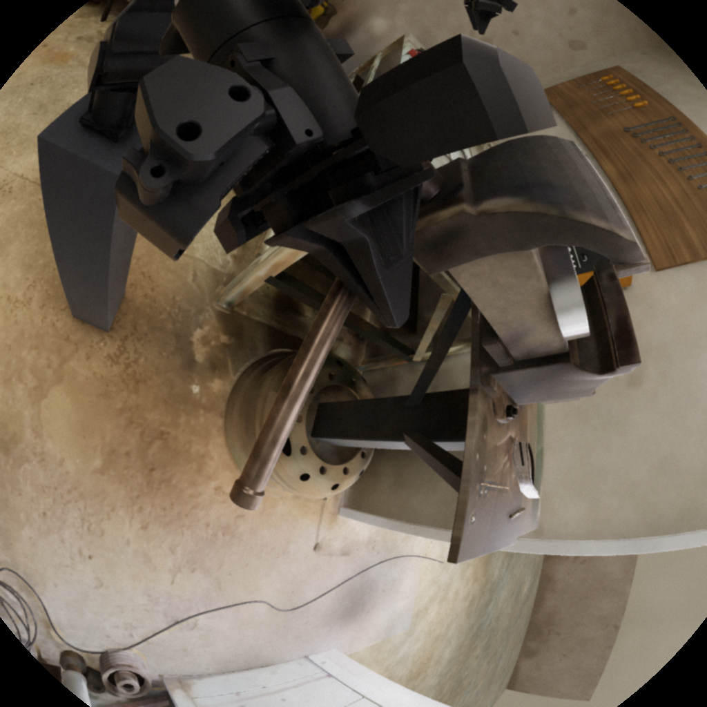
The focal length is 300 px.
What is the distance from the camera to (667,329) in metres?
0.579

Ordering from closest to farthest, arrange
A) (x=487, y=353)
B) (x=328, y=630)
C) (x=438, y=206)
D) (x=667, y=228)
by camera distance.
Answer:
1. (x=438, y=206)
2. (x=487, y=353)
3. (x=667, y=228)
4. (x=328, y=630)

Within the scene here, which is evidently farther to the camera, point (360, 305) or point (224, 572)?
point (360, 305)

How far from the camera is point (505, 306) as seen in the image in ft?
0.756

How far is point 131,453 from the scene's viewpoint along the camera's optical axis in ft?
2.424

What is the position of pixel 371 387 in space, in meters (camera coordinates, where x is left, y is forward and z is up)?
(-0.088, 1.449, -0.164)

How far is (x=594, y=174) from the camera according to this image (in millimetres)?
132

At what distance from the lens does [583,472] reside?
2.202ft

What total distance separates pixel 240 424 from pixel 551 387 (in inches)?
35.92

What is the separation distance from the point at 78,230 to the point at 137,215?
44.3 cm

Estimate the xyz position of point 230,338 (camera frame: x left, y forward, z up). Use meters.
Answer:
(0.456, 1.069, 0.055)

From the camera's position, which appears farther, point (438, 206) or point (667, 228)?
point (667, 228)

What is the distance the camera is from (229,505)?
0.936 metres

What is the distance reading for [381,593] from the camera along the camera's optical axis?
4.420ft

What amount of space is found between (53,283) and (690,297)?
2031mm

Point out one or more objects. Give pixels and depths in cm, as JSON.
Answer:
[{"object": "silver ball bearing", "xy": [573, 326], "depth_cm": 20.2}]

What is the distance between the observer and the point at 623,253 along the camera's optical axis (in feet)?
0.374

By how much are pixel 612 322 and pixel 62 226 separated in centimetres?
73.0
